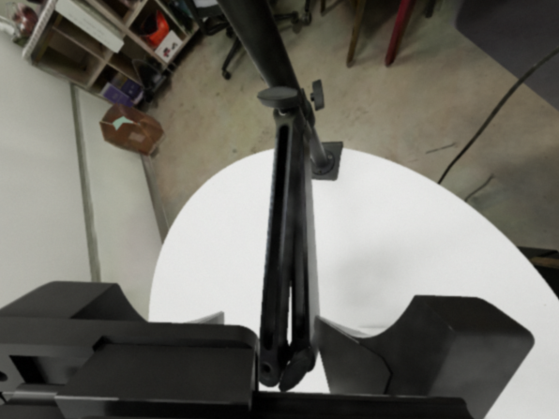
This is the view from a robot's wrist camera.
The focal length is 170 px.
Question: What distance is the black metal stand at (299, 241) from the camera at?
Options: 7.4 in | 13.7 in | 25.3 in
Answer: 7.4 in

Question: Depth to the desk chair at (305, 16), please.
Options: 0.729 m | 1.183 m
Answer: 1.183 m

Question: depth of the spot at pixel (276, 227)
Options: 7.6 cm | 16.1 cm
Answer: 16.1 cm

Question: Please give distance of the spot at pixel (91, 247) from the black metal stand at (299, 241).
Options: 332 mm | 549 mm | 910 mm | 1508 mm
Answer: 1508 mm

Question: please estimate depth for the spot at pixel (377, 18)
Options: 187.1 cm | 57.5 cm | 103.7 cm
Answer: 103.7 cm

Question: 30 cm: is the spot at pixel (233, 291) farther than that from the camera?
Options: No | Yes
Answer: Yes

